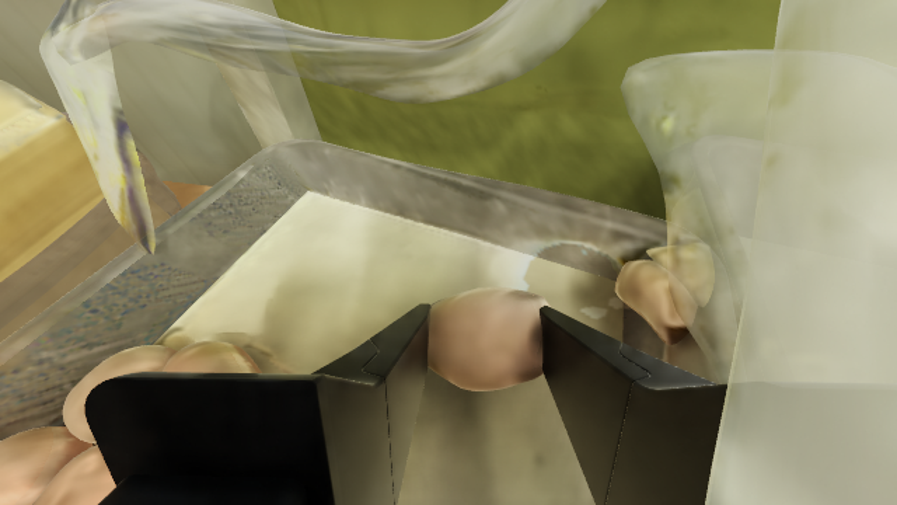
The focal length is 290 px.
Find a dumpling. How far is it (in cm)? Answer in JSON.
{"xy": [481, 355], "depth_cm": 8.7}
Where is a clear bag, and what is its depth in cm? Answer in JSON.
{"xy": [341, 58], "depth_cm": 12.2}
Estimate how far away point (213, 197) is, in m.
0.15
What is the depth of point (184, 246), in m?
0.14
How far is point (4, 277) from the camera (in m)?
0.12
